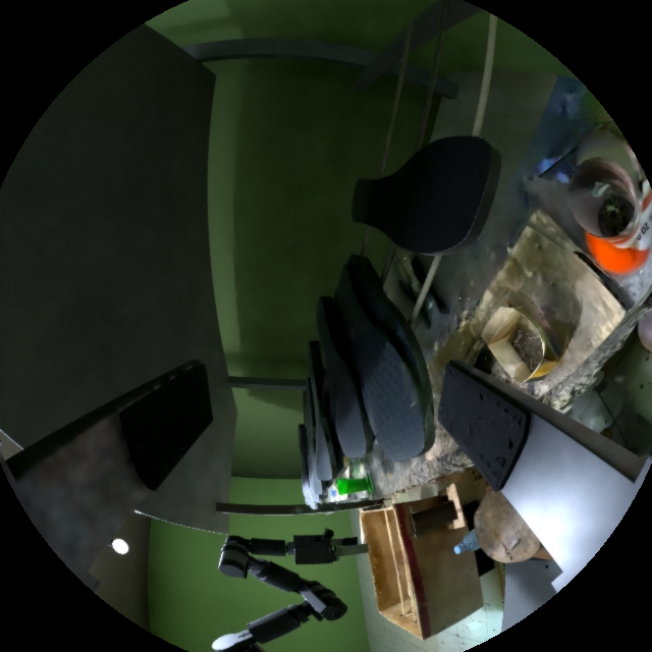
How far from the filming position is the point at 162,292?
418 mm

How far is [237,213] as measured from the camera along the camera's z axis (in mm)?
764

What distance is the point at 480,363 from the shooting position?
0.36 meters

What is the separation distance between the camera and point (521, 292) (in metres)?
0.28

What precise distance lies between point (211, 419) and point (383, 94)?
94.0 centimetres

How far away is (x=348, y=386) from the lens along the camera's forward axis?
26.5 cm

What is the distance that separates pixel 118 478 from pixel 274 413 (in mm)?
1717

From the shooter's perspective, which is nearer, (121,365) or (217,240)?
(121,365)

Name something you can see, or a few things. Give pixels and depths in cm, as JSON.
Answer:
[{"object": "open container", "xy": [493, 332], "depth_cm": 27.2}, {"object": "brown box", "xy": [434, 576], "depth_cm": 43.1}, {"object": "sole", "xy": [348, 430], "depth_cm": 25.7}]

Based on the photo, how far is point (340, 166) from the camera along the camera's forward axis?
69.7 centimetres

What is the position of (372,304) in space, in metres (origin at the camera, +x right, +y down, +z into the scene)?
(0.047, -0.022, 0.243)

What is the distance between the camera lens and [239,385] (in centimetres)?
110.3

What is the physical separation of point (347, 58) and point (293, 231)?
61.5cm

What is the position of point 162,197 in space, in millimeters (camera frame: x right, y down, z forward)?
(-313, -246, 347)

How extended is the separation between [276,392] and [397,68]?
5.199 feet

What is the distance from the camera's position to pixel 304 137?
0.62 metres

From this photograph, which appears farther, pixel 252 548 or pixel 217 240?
pixel 217 240
